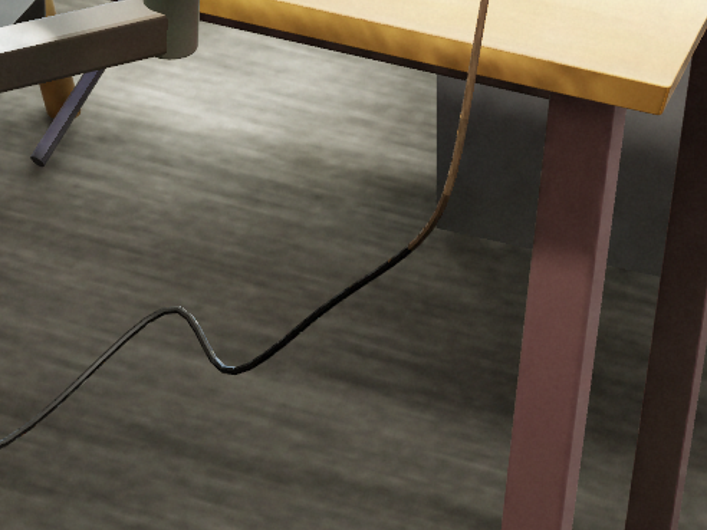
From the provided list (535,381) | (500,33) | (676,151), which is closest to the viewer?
(500,33)

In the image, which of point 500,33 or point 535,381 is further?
point 535,381

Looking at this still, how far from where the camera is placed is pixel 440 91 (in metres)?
2.825

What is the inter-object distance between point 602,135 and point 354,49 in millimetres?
161

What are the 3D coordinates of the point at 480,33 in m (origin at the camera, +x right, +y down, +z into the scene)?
(0.060, -0.109, 1.371)

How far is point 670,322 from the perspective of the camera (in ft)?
7.709

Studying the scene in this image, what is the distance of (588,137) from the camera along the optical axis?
67.50 inches

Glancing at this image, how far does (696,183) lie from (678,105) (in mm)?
488

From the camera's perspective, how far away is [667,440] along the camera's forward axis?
241.2 cm

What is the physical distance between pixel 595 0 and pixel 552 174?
0.352ft

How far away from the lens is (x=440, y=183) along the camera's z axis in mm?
2893

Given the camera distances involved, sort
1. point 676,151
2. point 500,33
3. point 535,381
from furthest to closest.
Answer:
point 676,151
point 535,381
point 500,33

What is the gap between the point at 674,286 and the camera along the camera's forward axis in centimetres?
233.0

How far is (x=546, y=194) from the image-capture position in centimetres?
174.6

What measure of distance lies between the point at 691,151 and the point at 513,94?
21.95 inches

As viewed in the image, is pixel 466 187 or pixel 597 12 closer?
pixel 597 12

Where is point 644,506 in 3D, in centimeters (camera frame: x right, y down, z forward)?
(24.6, 20.4, 245.6)

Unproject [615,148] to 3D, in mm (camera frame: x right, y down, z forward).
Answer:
(157, -70, 1736)

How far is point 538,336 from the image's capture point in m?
1.802

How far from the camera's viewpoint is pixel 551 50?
166.1 centimetres

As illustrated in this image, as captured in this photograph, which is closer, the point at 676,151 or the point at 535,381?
the point at 535,381

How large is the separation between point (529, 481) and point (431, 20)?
34.1cm

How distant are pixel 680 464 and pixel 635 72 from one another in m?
0.832
